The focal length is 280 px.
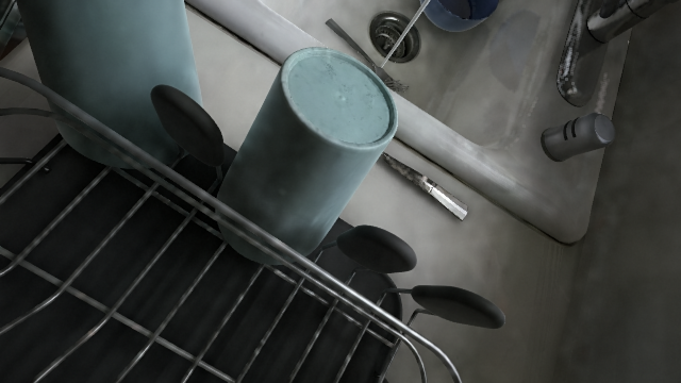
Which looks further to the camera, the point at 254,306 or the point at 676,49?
the point at 676,49

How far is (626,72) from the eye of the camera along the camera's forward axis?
0.44 meters

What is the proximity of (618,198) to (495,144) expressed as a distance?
184mm

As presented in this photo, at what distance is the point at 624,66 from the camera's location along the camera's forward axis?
1.440ft

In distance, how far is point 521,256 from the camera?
12.68 inches

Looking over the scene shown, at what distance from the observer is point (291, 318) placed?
0.22m

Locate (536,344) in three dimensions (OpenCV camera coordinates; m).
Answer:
(0.217, 0.169, 0.306)

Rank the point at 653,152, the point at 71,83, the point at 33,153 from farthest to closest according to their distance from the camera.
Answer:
the point at 653,152
the point at 33,153
the point at 71,83

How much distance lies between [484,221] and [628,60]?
1.331ft

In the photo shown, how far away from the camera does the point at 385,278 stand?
0.787 feet

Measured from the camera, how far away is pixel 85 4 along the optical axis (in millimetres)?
108

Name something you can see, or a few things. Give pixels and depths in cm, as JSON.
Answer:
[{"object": "faucet", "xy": [629, 13], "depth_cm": 35.3}, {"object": "teal cup", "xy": [324, 133], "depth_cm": 10.2}, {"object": "silver fork", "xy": [437, 192], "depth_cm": 29.5}, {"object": "grey air gap cap", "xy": [599, 136], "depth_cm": 30.0}]

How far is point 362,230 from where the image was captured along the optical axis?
0.14 m

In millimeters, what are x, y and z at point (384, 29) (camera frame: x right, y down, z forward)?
(95, -348, 594)

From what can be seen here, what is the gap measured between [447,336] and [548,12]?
19.49 inches

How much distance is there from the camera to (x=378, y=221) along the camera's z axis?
0.928ft

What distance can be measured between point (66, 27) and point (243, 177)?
9.1cm

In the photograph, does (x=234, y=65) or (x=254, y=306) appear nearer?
(x=254, y=306)
